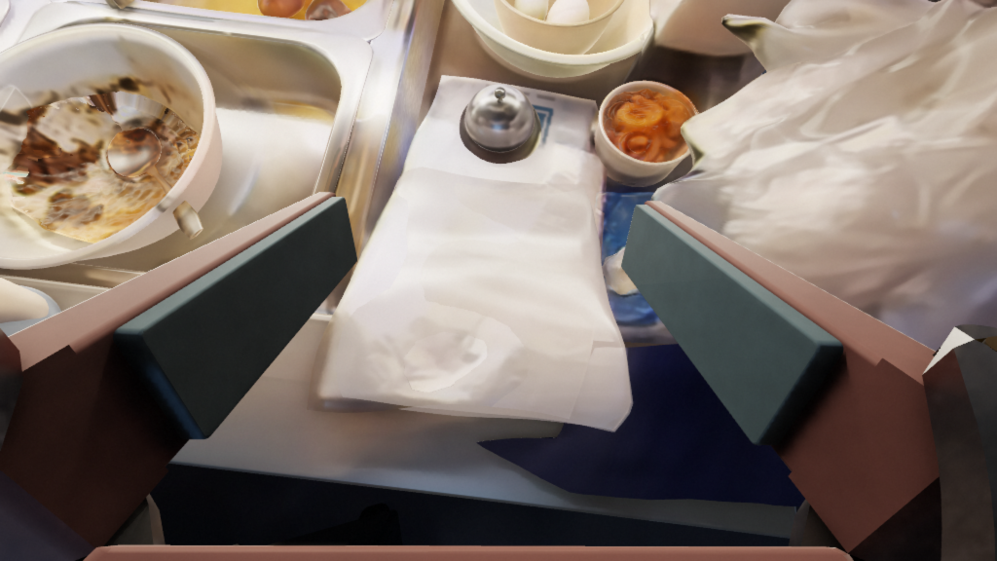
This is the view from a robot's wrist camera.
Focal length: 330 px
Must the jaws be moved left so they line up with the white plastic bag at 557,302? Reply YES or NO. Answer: NO
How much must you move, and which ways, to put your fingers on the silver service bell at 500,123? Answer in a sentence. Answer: I'd say 1 centimeter to the right, 1 centimeter up and 24 centimeters forward.
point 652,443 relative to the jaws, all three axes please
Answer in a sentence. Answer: Travel 10 centimeters to the right, 16 centimeters down and 3 centimeters forward.
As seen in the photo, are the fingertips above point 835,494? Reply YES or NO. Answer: YES.
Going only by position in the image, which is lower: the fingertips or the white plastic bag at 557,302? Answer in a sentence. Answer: The white plastic bag at 557,302 is lower in the image.
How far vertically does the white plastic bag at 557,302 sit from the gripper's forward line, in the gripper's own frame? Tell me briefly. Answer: That's 9 centimeters down, gripper frame.
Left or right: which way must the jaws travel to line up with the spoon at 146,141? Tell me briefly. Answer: For the spoon at 146,141, it's left.
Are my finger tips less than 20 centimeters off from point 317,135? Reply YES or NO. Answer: NO
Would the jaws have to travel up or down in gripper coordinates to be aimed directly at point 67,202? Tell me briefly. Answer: The gripper should go down.
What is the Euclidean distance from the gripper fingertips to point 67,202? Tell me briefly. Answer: Estimated at 44 centimeters.
